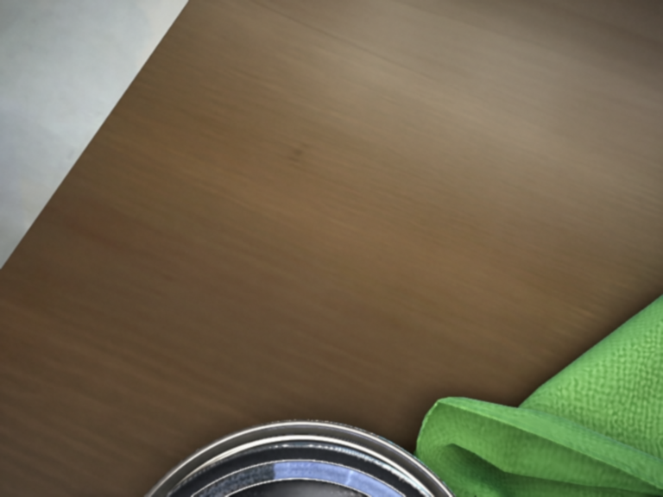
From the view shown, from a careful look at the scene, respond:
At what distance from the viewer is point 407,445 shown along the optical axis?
0.232 m

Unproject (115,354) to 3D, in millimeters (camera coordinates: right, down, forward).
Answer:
(-68, 33, 241)

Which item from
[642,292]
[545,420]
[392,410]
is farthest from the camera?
[642,292]

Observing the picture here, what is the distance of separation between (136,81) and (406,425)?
0.159 m

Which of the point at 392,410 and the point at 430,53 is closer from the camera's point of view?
the point at 392,410

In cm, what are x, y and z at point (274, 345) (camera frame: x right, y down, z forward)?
(-1.8, 3.1, 24.4)

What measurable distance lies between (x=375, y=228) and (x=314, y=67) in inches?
2.83

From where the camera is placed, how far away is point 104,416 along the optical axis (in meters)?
0.232

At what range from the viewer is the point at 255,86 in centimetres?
28.8

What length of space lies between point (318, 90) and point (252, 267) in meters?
0.077

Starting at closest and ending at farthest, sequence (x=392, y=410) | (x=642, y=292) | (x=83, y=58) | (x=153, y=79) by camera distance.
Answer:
1. (x=392, y=410)
2. (x=642, y=292)
3. (x=153, y=79)
4. (x=83, y=58)

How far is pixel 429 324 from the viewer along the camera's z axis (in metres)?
0.249

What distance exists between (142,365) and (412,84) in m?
0.143

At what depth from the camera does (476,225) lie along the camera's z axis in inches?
10.48

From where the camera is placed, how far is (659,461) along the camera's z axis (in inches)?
8.14

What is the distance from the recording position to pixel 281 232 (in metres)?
0.262

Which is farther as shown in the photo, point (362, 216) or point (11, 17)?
point (11, 17)

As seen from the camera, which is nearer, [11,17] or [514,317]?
[514,317]

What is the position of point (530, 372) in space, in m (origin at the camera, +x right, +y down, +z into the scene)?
(0.063, 0.039, 0.244)

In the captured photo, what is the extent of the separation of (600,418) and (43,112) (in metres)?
1.053

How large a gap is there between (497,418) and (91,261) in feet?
0.456

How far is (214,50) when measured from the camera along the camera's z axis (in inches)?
11.61

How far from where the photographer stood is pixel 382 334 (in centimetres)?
24.7
